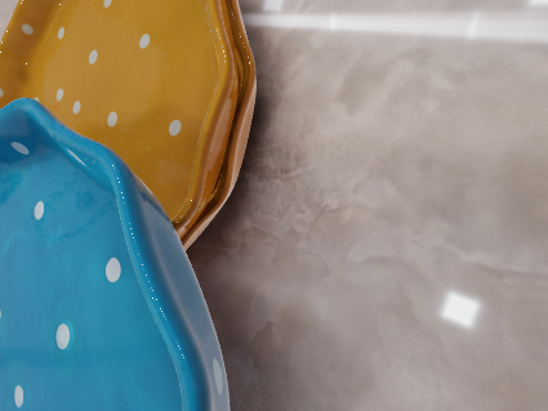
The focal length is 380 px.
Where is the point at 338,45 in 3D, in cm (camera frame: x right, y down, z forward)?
(2.3, -6.5, 16.4)

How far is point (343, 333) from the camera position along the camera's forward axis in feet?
0.52

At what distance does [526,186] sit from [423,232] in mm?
33

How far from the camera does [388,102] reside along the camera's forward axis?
0.510 feet

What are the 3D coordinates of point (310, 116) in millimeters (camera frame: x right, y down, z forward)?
(12, -38, 168)

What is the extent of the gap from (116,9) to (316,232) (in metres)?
0.15

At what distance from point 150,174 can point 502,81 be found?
0.447ft

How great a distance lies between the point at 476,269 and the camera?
14.1 cm

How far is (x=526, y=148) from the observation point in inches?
5.40

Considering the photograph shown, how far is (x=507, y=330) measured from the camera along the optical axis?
13.7cm

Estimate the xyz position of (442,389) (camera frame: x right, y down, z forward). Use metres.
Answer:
(0.056, 0.065, 0.144)

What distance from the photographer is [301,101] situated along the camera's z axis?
17.0 centimetres

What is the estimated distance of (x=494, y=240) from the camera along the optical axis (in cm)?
14.0

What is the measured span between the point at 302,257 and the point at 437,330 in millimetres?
56

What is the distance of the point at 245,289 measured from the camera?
17.8 cm

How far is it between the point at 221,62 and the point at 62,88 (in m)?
0.13

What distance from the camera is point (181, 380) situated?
6.4cm
